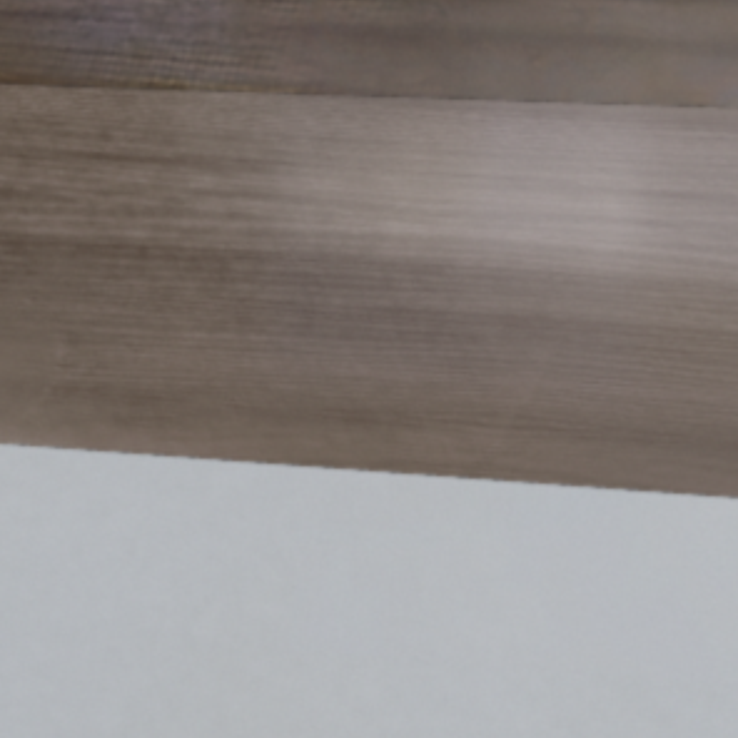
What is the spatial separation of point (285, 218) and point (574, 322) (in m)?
0.128

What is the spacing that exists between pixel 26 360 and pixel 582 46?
1.059 ft

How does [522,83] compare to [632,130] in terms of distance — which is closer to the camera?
[632,130]

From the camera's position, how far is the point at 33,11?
1.826ft

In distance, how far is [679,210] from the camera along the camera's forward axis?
41.3 centimetres

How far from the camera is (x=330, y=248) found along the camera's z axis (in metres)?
0.426

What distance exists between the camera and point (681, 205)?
0.413 metres

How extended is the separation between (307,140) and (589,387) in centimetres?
15.6

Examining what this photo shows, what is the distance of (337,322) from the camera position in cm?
43.0

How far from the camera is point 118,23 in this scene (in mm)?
554

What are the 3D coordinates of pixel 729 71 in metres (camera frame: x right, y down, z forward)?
(0.193, -0.160, 0.531)

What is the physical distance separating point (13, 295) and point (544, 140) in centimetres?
23.2

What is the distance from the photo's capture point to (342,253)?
42.6 cm

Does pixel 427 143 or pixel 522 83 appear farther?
pixel 522 83

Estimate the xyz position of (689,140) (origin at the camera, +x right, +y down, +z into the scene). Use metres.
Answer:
(0.131, -0.094, 0.409)

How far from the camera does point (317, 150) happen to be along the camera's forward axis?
0.421 meters

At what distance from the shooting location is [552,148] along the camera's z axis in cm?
41.4

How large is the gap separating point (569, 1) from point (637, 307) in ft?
0.673

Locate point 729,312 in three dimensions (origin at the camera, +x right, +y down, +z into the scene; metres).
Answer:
(0.150, -0.024, 0.417)

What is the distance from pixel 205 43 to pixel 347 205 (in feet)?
0.608
